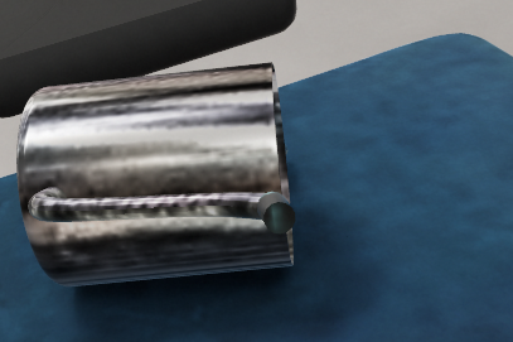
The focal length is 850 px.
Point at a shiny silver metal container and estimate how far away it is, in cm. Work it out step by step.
Location: (213, 162)
Endpoints: (19, 192), (286, 163)
Apparent size = sqrt((286 - 19)^2 + (192 - 163)^2) = 269 px
True size: about 7.9 cm
Distance from the camera = focal length * true size / apparent size = 850 * 7.9 / 269 = 25.0 cm
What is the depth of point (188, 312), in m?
0.28
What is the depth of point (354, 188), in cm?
32.3
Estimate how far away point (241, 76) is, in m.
0.26
